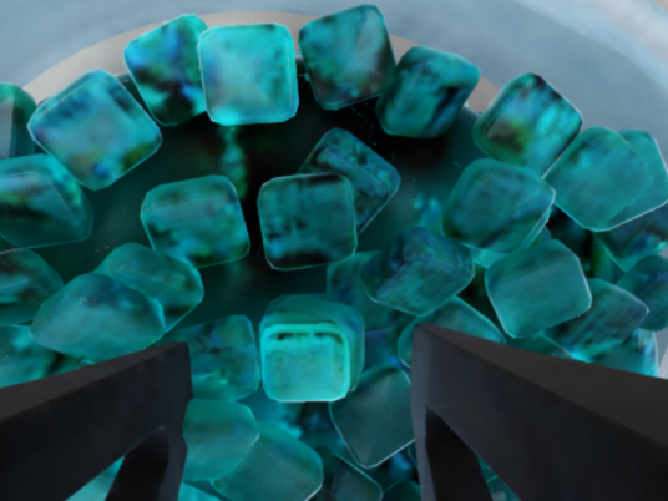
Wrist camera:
| the surface at 606,46 camera range | 0.106 m |
| depth to the surface at 435,66 | 0.100 m |
| the turquoise block at 302,358 to the surface at 342,156 dist | 0.035 m |
